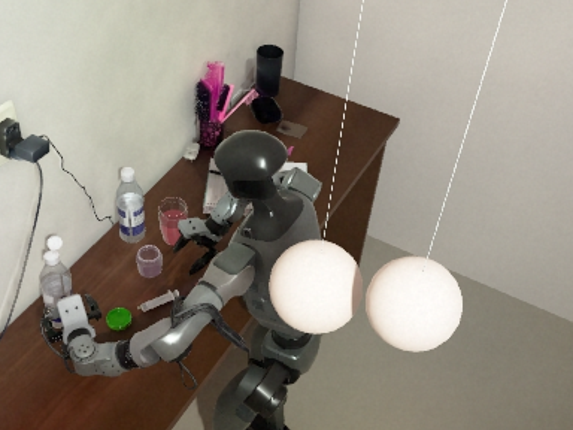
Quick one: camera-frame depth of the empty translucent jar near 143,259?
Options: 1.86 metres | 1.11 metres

1.86 metres

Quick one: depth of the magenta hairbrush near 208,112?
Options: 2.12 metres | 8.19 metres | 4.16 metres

2.12 metres

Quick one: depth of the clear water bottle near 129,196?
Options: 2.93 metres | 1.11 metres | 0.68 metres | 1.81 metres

1.81 metres

